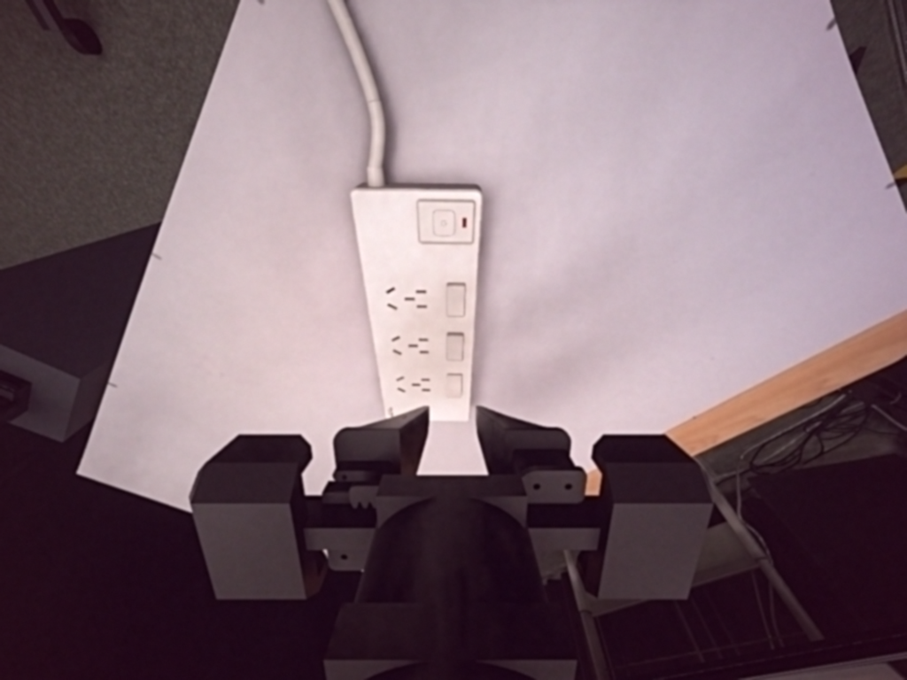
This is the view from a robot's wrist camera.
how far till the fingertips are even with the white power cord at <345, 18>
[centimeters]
2.3 centimeters
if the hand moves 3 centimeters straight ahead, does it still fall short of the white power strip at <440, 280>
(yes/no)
yes
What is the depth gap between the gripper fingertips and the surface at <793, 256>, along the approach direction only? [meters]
0.067 meters
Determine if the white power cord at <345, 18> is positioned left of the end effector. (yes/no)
yes
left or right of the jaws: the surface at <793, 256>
right
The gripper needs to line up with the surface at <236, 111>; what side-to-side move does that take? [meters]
left by 0.137 meters
